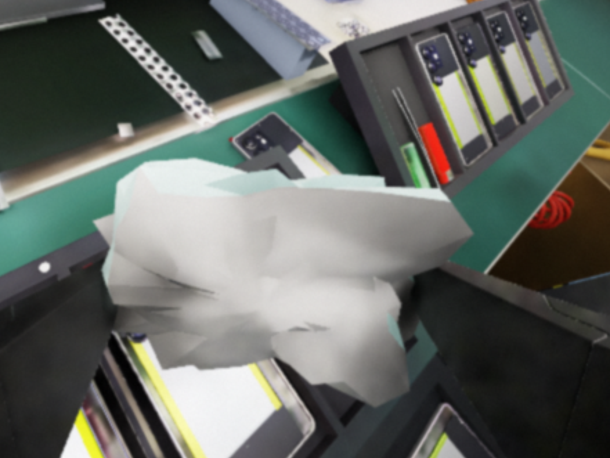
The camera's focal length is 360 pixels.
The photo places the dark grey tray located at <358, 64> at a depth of 37 cm.
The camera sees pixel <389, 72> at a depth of 43 cm.
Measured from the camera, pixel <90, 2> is 34 cm away.
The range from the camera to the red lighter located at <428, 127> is 45 cm.
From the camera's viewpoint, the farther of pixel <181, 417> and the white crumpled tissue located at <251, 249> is pixel <181, 417>.
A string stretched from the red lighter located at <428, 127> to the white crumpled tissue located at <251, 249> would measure 41 cm.
